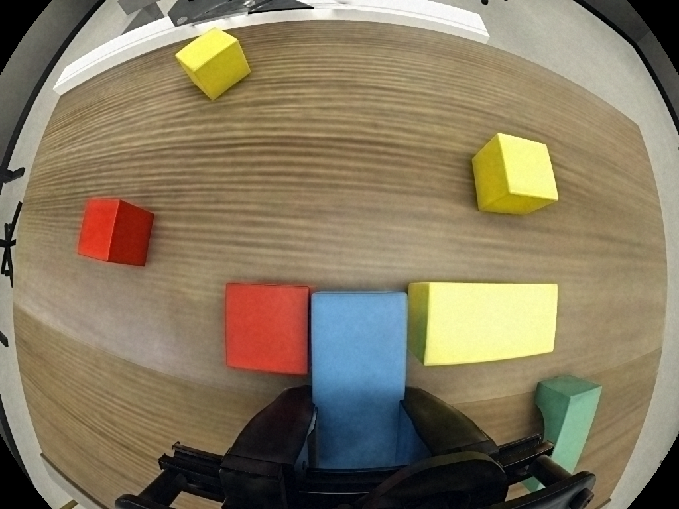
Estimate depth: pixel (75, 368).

Roughly 104 mm.

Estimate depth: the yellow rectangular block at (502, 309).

Roughly 80 mm.

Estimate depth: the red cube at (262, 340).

Roughly 80 mm.

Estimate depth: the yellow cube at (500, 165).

Roughly 90 mm.

